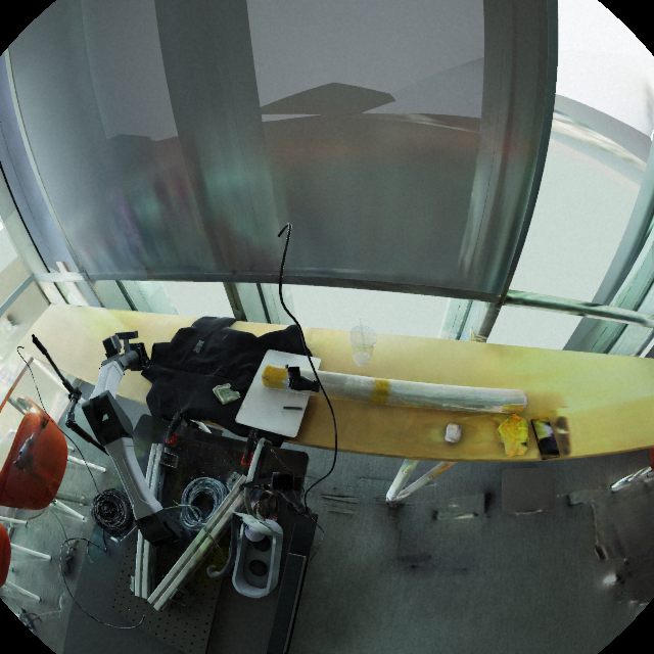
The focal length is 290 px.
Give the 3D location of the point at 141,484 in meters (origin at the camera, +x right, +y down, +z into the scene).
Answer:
(-0.436, 0.371, 0.521)

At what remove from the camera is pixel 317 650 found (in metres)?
0.709

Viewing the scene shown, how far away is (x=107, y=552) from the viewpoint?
48.8cm

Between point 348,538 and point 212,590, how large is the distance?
33.14 inches

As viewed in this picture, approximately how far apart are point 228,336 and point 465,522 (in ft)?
4.557

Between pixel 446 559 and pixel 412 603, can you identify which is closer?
pixel 412 603

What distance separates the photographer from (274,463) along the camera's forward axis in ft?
2.353

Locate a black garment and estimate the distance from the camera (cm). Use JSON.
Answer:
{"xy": [188, 368], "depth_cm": 99.8}

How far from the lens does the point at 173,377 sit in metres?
0.964

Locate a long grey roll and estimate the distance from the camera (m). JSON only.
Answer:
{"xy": [468, 400], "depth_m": 0.775}

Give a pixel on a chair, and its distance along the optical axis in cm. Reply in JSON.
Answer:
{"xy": [39, 479], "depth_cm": 85.5}

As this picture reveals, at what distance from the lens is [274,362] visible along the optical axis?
3.229 ft

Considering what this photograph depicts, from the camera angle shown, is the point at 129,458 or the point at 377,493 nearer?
the point at 129,458

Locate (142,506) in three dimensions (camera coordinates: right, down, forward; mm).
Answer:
(-424, 412, 489)

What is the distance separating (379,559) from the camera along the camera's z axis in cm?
102.7

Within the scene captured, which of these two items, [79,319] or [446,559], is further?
[79,319]

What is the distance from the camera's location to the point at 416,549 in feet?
3.412

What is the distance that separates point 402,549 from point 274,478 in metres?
1.055

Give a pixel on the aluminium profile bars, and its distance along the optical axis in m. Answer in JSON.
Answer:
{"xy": [165, 588], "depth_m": 0.423}

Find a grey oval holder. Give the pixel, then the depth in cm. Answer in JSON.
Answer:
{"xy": [261, 556], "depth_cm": 51.5}

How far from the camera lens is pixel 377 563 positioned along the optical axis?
1014 millimetres

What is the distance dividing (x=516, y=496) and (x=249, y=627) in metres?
1.387
